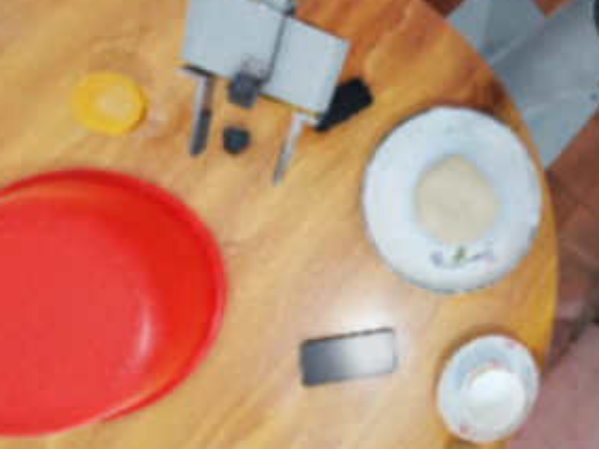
How far away from the viewer does the large white plate near [389, 178] sit? 67.4 cm
Camera distance of the black phone near [313, 365]? 72.1 cm
I want to know how far the spot at pixel [454, 382] is from the camera. 69.7 cm
what's the real distance the large white plate near [389, 178] to the small white bowl near [500, 405] 47.9 cm
